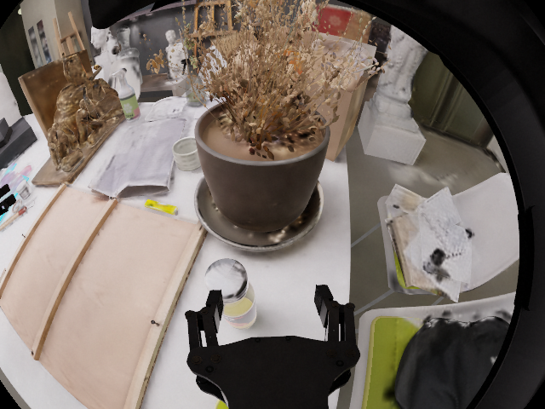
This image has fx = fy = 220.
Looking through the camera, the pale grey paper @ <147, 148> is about 57.7 cm away.
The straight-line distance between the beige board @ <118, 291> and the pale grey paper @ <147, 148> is 41.7 cm.
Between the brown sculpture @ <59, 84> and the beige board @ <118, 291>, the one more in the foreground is the beige board.
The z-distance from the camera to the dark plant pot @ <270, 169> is 28.8 cm.
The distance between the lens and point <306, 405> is 6.7 cm.
